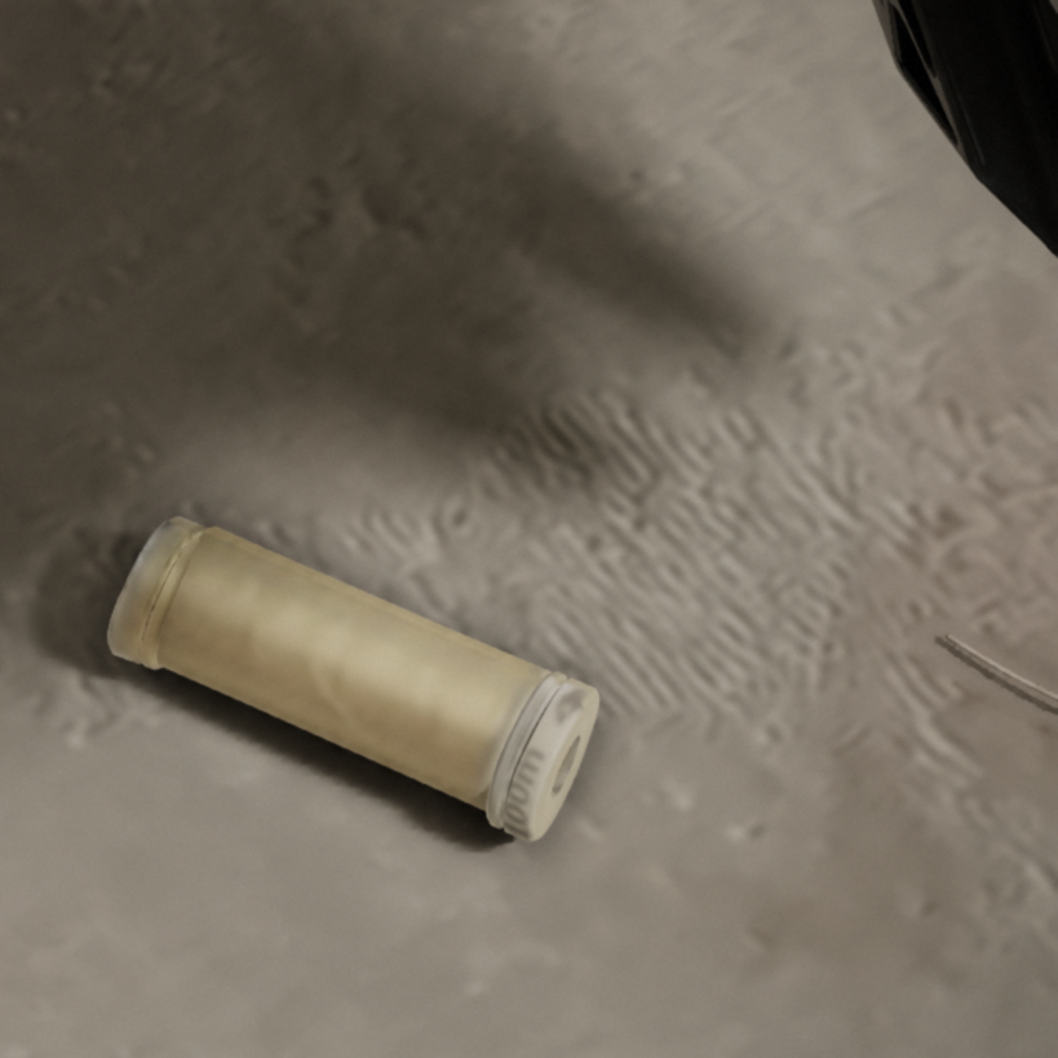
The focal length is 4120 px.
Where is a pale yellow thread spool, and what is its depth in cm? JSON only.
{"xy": [536, 740], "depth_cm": 43.3}
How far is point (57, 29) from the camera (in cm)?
48.7
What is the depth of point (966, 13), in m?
0.340
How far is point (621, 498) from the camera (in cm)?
46.3
